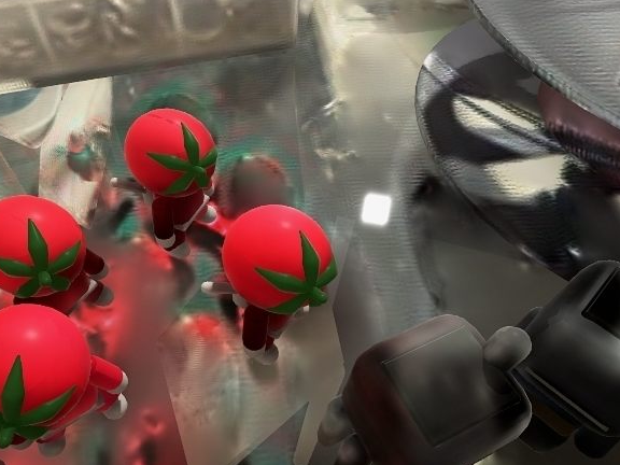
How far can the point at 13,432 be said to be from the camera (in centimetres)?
7.9

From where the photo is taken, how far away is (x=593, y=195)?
0.619ft

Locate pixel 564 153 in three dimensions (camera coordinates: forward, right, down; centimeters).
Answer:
(20.2, 9.9, -3.1)

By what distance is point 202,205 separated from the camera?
0.503 ft

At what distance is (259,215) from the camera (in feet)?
0.349

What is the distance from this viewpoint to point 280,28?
227 mm

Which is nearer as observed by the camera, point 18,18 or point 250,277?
point 250,277

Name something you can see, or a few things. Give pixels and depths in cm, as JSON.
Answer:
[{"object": "red tomato toy", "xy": [6, 372], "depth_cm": 8.0}]

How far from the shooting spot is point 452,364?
8.4 cm

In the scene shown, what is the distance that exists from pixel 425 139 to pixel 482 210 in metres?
0.041

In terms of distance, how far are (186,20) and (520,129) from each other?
152mm

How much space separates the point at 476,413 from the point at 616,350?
3.1 cm

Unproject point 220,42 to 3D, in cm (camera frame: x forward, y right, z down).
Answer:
(22.0, -4.5, -8.9)

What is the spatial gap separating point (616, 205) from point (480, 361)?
0.134m

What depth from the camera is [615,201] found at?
187 mm

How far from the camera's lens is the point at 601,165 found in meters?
0.192
